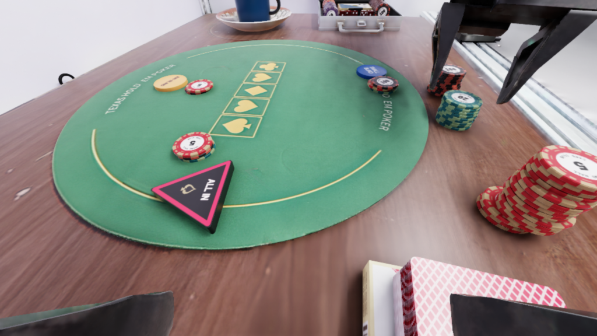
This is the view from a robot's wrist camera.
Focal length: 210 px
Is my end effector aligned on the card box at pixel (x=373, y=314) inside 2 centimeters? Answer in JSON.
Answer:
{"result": false}
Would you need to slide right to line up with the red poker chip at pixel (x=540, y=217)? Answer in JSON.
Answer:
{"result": true}
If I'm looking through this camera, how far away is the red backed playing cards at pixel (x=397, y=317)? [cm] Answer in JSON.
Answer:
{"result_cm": 10.9}
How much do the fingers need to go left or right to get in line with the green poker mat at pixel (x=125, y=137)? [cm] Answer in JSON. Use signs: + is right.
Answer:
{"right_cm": -20.6}
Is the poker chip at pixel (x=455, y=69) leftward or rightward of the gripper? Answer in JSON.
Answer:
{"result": "right"}
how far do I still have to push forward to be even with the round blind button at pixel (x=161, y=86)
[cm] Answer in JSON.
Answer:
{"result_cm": 25.0}
